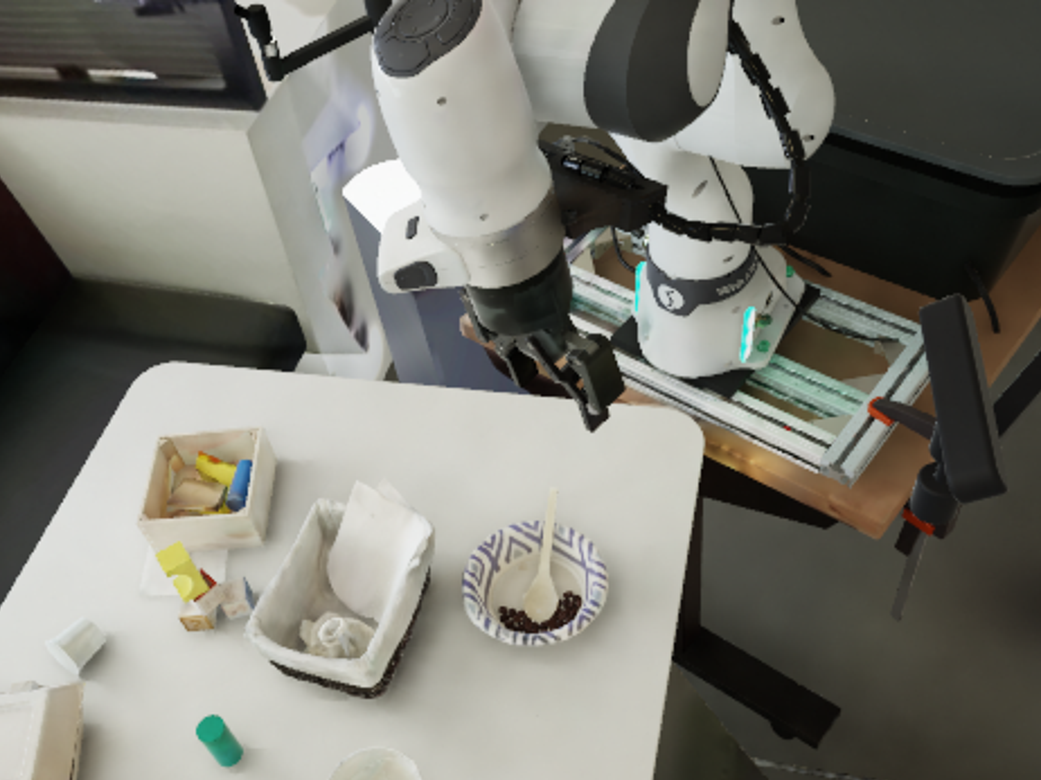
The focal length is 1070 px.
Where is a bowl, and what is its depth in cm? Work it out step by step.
Location: (492, 582)
Opposite edges: (462, 582), (607, 582)
Apparent size = 607 - 462 = 145 px
Physical size ≈ 15.1 cm
Depth = focal length · physical size / apparent size = 1070 · 15.1 / 145 = 111.4 cm
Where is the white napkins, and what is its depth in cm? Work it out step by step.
Location: (370, 542)
Opposite edges: (353, 612), (398, 493)
Apparent size = √((398 - 353)² + (612 - 493)²) = 127 px
Physical size ≈ 14.2 cm
Depth = focal length · physical size / apparent size = 1070 · 14.2 / 127 = 119.6 cm
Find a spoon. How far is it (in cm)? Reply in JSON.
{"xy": [541, 594], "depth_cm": 113.1}
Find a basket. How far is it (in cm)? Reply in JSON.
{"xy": [309, 598], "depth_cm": 116.0}
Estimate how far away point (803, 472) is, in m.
1.198
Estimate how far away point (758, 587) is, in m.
1.920
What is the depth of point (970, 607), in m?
1.832
